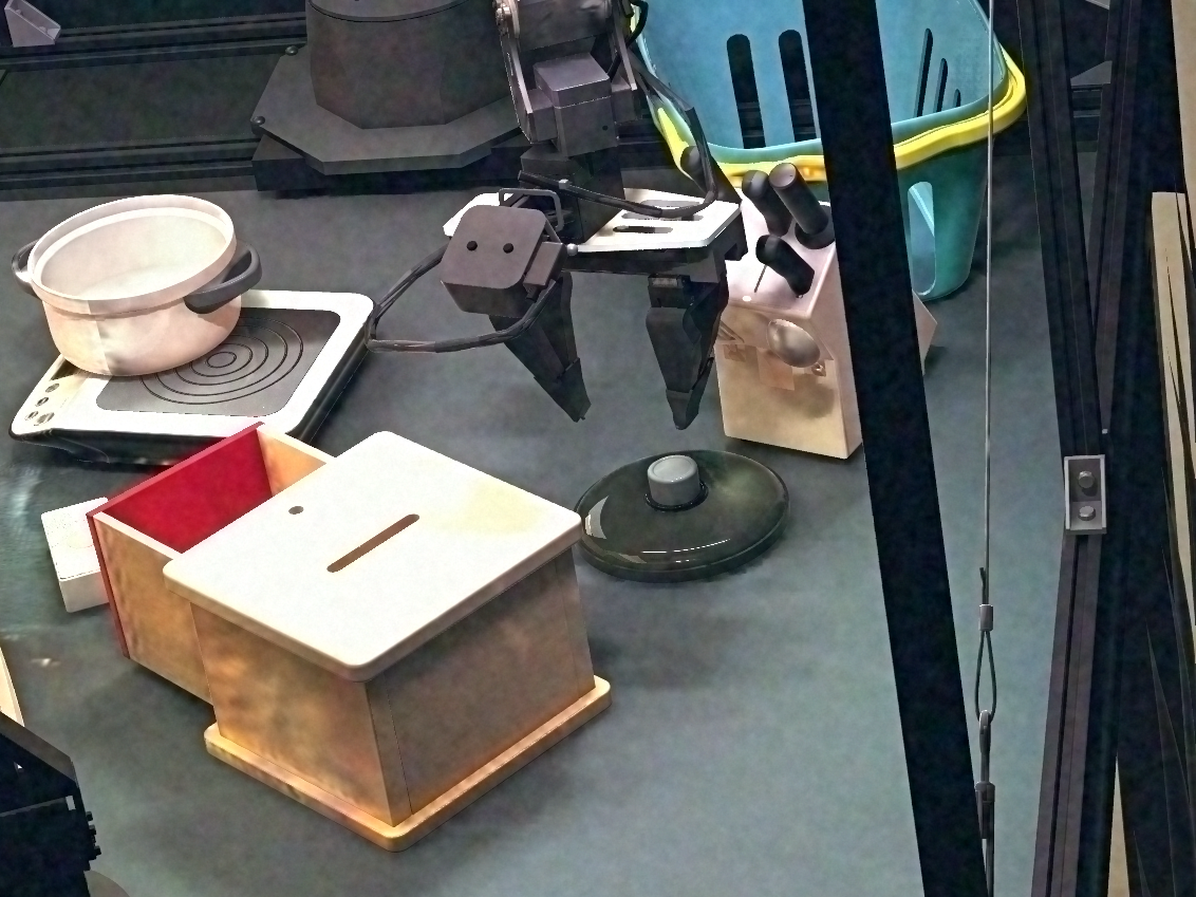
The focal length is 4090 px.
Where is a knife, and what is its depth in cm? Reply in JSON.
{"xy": [774, 247], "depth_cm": 203.9}
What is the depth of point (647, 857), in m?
1.89
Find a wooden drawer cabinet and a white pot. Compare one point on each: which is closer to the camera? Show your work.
Wooden drawer cabinet: pixel (408, 657), depth: about 189.5 cm
White pot: pixel (143, 272), depth: about 234.4 cm
Compare the depths: 189.5 < 234.4
Closer: wooden drawer cabinet
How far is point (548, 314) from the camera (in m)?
2.09
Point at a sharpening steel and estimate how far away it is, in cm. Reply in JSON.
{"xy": [809, 211], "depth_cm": 207.1}
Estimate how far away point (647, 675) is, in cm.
201.5
